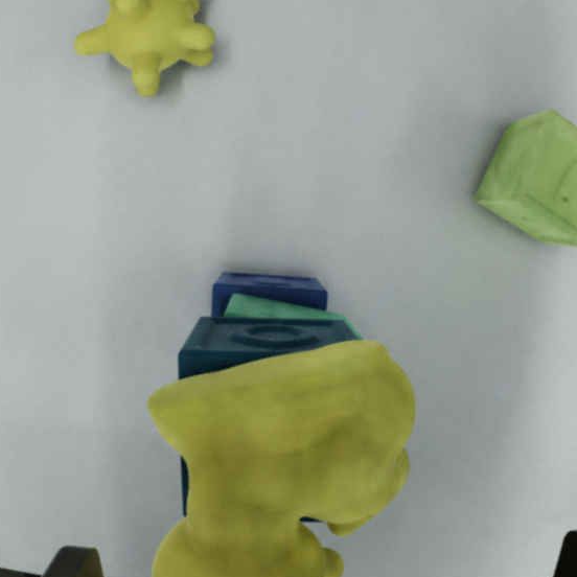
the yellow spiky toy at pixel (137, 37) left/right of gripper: left
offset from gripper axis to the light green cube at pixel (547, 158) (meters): 0.12 to the right and 0.10 up
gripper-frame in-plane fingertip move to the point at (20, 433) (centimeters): 18 to the left and 7 down
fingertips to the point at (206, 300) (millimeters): 222
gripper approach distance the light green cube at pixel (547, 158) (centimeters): 16
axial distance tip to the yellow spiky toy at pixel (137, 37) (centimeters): 16
